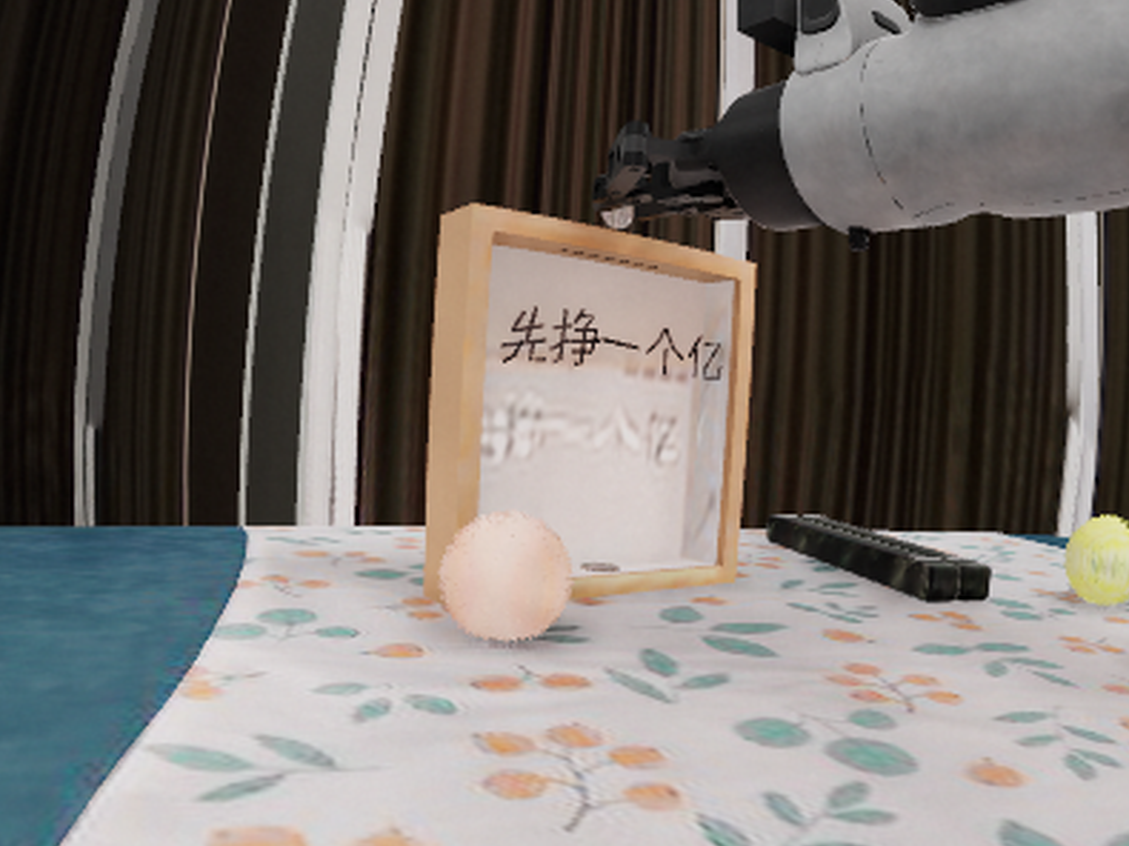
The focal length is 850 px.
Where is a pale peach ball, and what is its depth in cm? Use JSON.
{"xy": [521, 578], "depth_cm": 39.0}
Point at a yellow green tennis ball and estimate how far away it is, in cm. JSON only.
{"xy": [1121, 564], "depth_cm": 53.2}
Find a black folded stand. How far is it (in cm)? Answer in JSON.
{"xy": [870, 555], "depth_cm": 61.4}
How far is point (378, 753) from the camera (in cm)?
26.6
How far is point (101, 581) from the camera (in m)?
0.47
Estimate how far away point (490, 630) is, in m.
0.40
